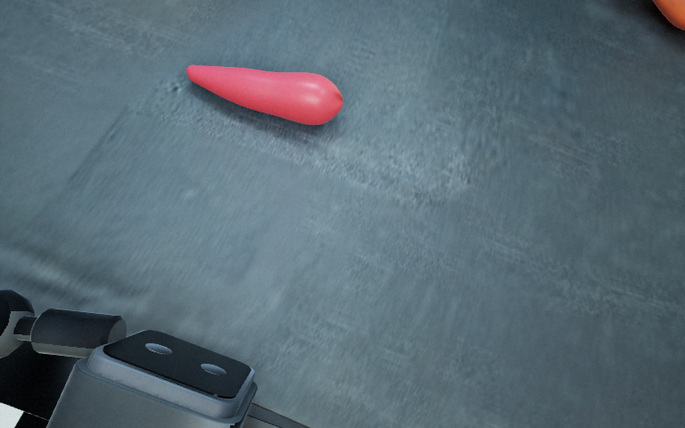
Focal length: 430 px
Query: Depth ordering question: the point at x=69, y=197 in front of the point at x=290, y=122 relative to the camera?
Result: yes
Query: Can you tell me whether the point at x=172, y=303 or the point at x=267, y=132 is closer to the camera?
Result: the point at x=172, y=303
Query: what's the real distance the point at x=290, y=122 to the point at x=650, y=323
Answer in cm.
Result: 18.8 cm
